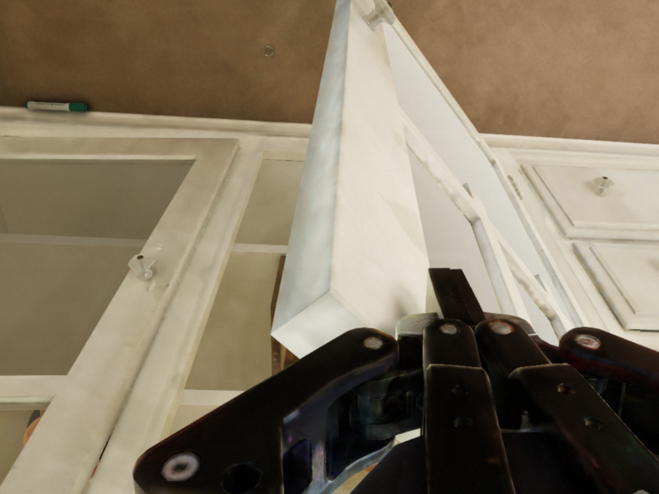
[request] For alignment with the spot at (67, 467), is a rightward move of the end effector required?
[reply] no
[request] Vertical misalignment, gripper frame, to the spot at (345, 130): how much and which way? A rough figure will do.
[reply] up 4 cm
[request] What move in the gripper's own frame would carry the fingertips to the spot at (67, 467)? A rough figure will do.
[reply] left 27 cm / down 25 cm / forward 22 cm
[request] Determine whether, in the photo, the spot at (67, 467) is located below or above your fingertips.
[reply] below
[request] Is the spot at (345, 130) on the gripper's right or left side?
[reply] left
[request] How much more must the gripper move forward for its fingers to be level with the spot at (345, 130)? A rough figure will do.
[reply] approx. 8 cm
